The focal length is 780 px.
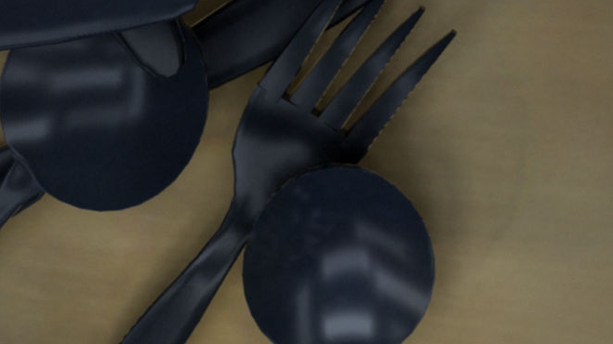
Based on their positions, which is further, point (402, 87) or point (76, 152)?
point (76, 152)

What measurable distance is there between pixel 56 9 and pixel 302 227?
0.065 m

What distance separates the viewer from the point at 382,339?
0.163 m

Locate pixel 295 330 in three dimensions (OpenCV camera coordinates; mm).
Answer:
(-2, 33, 161)

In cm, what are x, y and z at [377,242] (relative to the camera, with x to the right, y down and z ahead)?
(1.4, 1.4, 15.3)

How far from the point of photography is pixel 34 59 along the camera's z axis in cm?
14.2

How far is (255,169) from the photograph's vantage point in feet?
0.487

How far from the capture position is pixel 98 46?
13.9cm

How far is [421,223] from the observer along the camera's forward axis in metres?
0.143

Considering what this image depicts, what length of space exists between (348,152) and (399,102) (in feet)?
0.051

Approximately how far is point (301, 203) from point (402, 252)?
0.023 metres

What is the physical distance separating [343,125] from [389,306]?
41mm

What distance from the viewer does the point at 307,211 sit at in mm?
147

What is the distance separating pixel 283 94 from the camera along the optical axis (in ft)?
0.460

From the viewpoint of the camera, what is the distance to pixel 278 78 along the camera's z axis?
138 millimetres

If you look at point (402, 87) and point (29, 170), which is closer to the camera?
point (402, 87)
